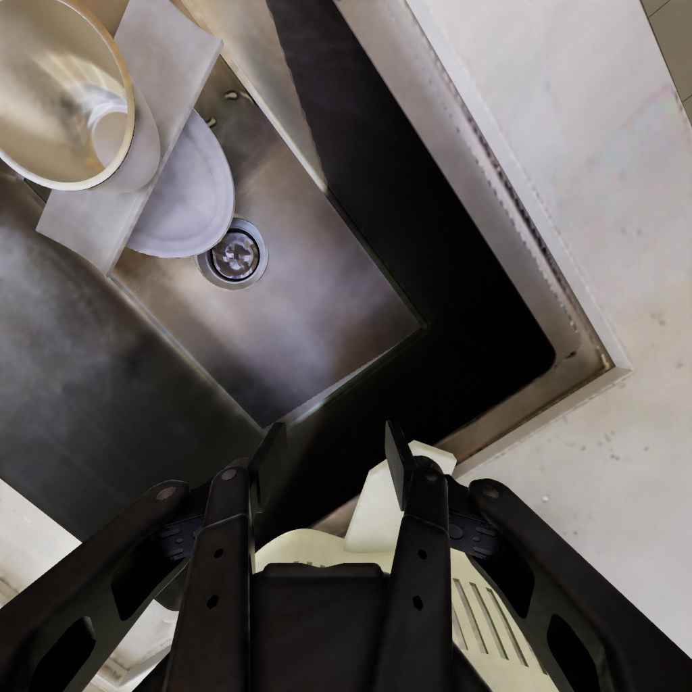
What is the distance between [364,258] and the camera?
31.6 centimetres

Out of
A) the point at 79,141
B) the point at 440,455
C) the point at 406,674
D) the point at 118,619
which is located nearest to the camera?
the point at 406,674

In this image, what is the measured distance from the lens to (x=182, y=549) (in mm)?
69

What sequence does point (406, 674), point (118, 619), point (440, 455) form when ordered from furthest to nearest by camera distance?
point (440, 455), point (118, 619), point (406, 674)

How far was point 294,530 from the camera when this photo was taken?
0.485ft

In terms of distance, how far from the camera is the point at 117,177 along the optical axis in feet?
0.685

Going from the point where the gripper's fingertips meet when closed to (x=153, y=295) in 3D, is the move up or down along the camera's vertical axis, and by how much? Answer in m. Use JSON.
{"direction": "up", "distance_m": 0.132}

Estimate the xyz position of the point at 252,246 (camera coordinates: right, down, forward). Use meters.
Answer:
(-0.145, -0.154, 0.320)

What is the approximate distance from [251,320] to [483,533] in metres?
0.348

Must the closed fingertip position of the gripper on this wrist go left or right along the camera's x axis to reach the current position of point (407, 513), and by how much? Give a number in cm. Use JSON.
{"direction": "right", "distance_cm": 2.5}

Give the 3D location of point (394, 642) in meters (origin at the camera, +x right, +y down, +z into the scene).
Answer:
(0.008, 0.052, 0.036)

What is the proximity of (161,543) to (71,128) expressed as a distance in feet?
1.435

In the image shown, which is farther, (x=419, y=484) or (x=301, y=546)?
(x=301, y=546)

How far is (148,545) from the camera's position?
0.071 m

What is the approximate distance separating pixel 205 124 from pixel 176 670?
0.428 metres

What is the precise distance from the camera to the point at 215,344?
343mm

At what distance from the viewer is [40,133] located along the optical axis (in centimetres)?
22.1

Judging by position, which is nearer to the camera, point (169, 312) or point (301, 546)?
point (301, 546)

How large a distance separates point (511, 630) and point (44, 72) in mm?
579

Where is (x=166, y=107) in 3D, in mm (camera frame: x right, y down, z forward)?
(-212, -282, 244)

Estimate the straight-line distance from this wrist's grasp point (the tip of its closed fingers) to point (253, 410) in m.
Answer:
0.292

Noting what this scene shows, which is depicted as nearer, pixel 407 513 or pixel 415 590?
pixel 415 590

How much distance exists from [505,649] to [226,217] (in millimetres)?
429

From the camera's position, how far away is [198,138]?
0.869ft

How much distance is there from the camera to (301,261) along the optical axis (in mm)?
318

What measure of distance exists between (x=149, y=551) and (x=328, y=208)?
36.1cm

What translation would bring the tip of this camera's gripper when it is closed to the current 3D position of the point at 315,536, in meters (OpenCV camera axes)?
(-0.015, 0.080, 0.016)
